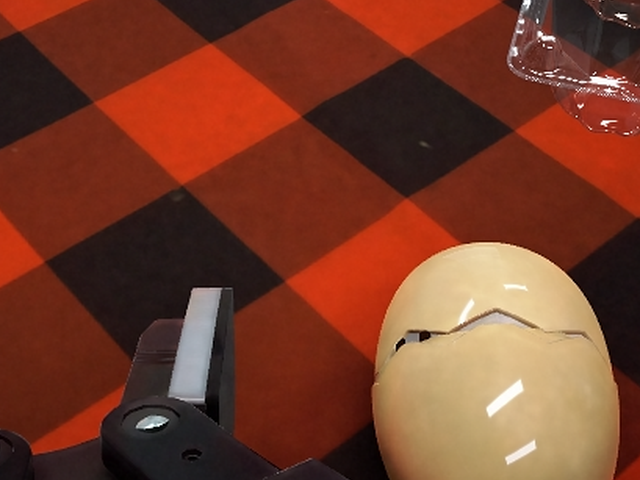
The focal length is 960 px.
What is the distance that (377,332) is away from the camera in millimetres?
220

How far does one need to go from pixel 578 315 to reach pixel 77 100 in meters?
0.154

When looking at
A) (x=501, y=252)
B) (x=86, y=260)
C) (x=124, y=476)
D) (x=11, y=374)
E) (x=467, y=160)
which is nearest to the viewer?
(x=124, y=476)

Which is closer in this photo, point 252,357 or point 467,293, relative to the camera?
point 467,293

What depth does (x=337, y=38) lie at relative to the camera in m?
0.286

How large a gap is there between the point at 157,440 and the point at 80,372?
108 millimetres

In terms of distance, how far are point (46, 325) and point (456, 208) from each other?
10.5cm

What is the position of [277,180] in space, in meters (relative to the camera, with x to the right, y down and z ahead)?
(-0.011, -0.015, 0.248)

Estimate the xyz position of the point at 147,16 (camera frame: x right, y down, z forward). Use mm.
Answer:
(-52, -68, 289)

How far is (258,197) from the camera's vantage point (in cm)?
24.4

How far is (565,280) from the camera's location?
182mm

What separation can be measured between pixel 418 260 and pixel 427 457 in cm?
7.9

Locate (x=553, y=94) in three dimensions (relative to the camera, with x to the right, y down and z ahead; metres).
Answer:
(0.065, -0.041, 0.274)

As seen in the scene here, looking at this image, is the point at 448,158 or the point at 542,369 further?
the point at 448,158

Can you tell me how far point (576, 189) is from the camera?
0.251 m

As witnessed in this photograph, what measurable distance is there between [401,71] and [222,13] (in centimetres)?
5.8

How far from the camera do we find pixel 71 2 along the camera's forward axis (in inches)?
11.49

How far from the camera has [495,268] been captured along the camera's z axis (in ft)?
0.582

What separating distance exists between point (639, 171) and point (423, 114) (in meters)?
0.058

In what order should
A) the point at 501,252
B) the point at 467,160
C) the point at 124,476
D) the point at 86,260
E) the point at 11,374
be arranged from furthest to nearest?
1. the point at 467,160
2. the point at 86,260
3. the point at 11,374
4. the point at 501,252
5. the point at 124,476

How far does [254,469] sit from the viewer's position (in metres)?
0.102

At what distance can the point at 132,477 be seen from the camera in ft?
0.337

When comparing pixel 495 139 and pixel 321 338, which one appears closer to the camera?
pixel 321 338
